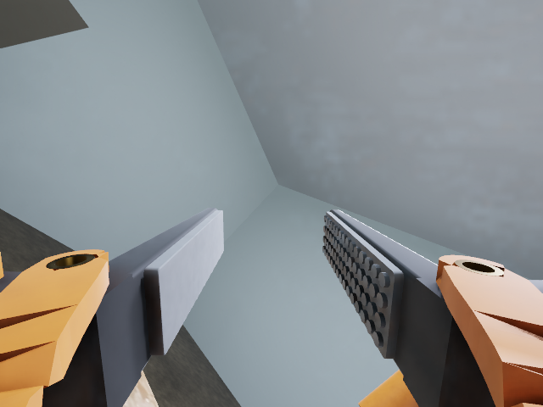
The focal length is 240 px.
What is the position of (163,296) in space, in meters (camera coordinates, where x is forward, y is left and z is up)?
(0.050, 0.023, -0.020)

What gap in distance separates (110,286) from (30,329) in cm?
1.7

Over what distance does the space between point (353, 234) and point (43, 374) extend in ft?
0.230

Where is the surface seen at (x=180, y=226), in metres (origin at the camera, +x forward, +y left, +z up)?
(0.076, 0.029, -0.008)

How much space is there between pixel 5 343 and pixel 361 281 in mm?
66

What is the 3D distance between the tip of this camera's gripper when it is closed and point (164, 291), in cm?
6.7

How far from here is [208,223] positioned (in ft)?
0.277

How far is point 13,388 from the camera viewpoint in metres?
0.018

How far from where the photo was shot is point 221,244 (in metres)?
0.107

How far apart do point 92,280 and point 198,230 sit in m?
0.044

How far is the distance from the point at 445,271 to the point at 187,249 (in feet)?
0.186

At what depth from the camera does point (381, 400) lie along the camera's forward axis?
0.256 m

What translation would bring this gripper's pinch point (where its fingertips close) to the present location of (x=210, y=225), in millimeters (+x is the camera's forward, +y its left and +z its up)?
(-25, 23, 5)

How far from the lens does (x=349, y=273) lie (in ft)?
0.235

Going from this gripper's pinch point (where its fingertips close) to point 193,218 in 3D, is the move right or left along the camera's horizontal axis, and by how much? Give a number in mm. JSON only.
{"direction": "left", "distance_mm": 30}

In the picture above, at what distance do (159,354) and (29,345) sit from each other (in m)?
0.036

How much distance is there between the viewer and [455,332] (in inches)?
1.37

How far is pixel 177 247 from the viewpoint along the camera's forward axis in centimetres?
6.0

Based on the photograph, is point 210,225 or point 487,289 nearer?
point 487,289

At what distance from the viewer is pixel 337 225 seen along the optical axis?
90 millimetres

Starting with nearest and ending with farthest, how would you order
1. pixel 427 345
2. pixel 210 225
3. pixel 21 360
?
pixel 21 360 → pixel 427 345 → pixel 210 225

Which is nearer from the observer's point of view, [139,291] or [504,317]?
[504,317]

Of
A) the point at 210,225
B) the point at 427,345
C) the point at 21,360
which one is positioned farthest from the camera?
the point at 210,225

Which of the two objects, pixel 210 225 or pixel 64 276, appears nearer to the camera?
pixel 64 276

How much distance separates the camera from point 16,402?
1.6cm

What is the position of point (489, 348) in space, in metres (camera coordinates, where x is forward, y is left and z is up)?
(0.022, -0.020, -0.014)
